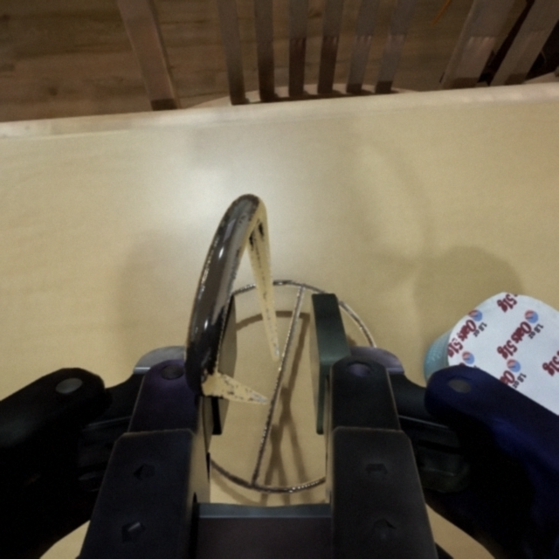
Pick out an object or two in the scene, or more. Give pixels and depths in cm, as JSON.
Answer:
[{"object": "chair", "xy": [234, 66], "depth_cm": 62.6}, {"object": "metal holder", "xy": [198, 352], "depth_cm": 6.7}]

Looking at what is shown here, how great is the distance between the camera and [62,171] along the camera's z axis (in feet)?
1.386

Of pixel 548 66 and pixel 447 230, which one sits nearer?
pixel 447 230

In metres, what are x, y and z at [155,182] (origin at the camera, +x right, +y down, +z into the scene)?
(-0.118, -0.092, 0.420)

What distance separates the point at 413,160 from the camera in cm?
42.9

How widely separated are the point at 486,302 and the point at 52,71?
1494 millimetres

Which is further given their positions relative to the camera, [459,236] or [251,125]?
[251,125]

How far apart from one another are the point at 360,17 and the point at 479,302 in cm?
41.5

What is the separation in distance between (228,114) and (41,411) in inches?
16.10

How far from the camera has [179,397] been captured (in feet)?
0.265

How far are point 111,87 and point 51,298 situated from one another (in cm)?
116.7

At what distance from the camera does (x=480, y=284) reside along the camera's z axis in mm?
396

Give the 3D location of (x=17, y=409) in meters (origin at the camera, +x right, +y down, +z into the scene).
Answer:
(-0.045, 0.023, 0.077)

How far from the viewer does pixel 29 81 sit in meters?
1.348

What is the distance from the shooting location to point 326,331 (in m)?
0.109

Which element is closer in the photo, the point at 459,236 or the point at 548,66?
the point at 459,236

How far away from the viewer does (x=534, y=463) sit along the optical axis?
0.225 ft

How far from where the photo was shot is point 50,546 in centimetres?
8.2
